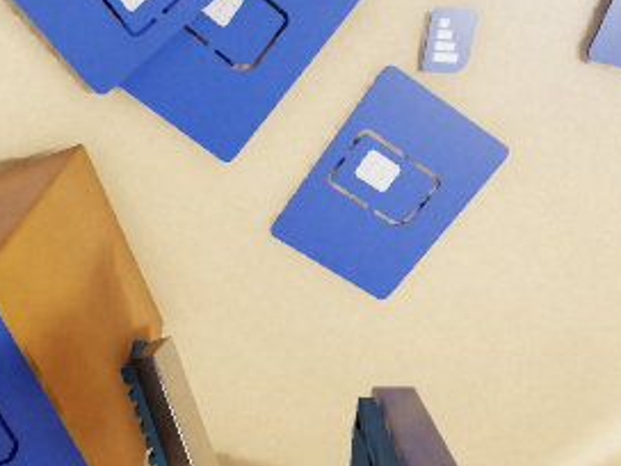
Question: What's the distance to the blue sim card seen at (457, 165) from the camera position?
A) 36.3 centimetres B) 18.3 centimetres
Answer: B

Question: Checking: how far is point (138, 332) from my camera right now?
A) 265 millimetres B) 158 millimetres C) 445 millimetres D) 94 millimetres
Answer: B

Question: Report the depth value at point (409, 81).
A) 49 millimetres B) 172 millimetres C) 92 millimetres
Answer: B

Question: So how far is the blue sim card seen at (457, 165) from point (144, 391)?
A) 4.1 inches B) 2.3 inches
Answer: A

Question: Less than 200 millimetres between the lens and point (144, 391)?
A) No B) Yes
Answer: B

